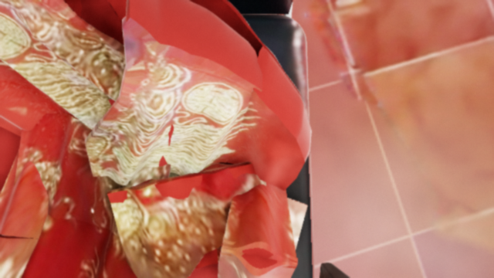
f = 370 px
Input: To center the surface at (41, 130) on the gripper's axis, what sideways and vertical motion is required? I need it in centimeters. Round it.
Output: Go 19 centimeters left and 5 centimeters down.
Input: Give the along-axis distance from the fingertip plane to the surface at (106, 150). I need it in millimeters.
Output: Roughly 226 millimeters.
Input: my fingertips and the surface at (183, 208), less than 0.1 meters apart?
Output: no
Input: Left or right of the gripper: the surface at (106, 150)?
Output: The answer is left.
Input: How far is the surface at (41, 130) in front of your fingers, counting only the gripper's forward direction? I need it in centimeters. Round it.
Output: 28 centimeters.
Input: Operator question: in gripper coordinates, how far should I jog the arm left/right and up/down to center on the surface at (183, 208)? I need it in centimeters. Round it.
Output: Move 5 centimeters left and 12 centimeters down.
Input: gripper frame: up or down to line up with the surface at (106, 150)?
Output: Move the gripper down.
